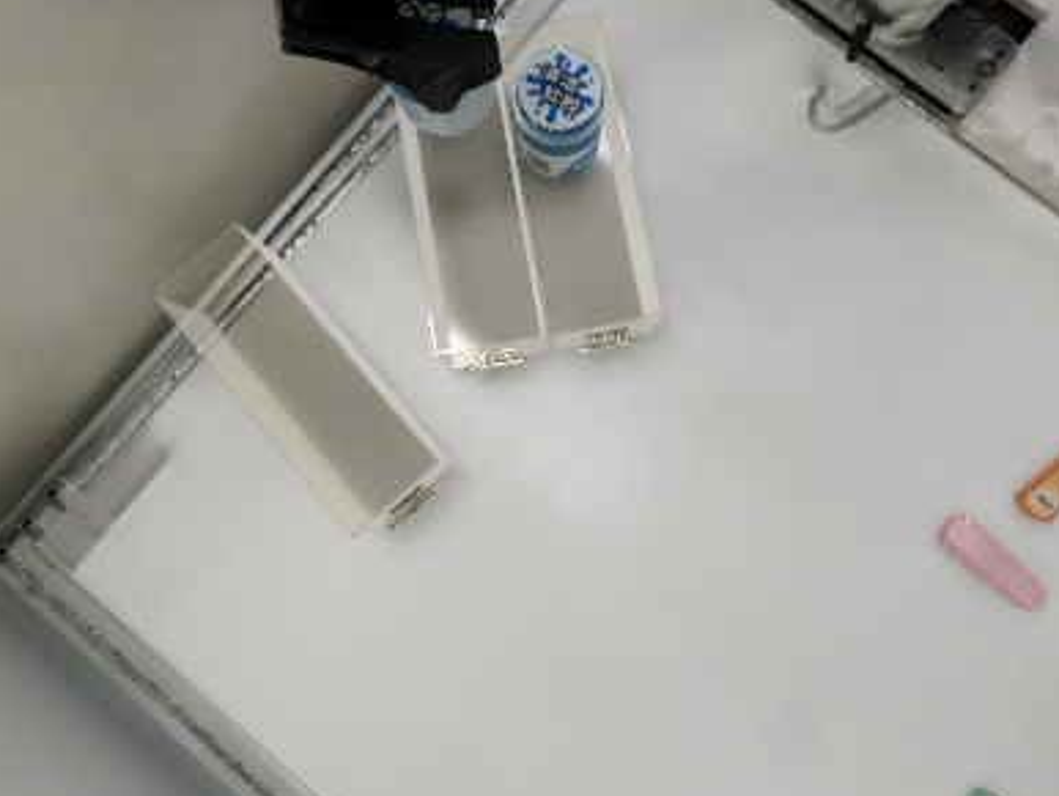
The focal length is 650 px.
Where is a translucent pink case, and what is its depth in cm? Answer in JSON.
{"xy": [958, 531], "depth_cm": 48.5}
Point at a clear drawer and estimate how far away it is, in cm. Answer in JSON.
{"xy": [462, 179], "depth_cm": 52.7}
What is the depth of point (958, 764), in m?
0.48
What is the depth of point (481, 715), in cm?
49.0
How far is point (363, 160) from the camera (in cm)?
55.4
